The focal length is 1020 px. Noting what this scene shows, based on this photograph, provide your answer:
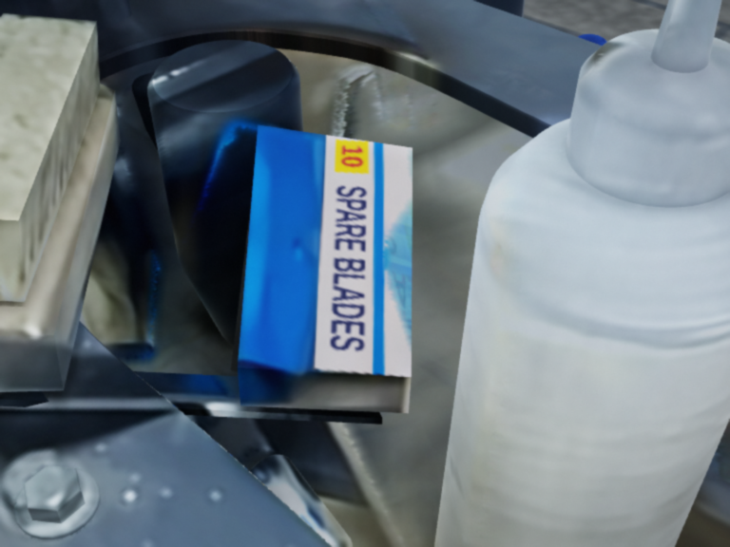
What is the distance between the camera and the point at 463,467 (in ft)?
0.768

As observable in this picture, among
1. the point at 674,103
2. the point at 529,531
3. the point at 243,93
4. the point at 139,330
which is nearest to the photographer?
the point at 674,103

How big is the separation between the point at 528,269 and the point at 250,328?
0.263 ft

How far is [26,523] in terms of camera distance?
20.0cm

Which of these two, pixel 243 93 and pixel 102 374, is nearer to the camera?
pixel 102 374

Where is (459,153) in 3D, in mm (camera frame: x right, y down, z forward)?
(31, -40, 338)

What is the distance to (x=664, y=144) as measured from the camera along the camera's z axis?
16.6cm

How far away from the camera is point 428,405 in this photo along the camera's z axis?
33.3cm

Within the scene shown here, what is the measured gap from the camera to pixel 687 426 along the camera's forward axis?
197mm

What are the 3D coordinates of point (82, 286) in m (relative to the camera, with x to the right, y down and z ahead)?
(-0.066, 0.003, 0.236)

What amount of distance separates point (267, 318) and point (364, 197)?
0.140 feet

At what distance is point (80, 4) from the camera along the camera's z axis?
34.0 cm

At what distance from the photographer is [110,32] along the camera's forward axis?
1.153 ft

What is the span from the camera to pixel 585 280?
0.177 meters

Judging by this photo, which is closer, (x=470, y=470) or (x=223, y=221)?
(x=470, y=470)

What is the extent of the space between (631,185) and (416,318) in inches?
7.46

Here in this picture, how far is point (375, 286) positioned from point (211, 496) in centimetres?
7.1

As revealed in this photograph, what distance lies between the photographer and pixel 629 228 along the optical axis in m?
0.175

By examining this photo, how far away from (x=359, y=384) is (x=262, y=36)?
15.7cm

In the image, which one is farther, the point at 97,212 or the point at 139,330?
the point at 139,330

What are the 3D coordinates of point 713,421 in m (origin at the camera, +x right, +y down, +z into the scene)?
(0.069, 0.029, 0.201)

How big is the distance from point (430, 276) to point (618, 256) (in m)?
0.189

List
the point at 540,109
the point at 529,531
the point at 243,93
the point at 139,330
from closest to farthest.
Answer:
the point at 529,531
the point at 243,93
the point at 540,109
the point at 139,330
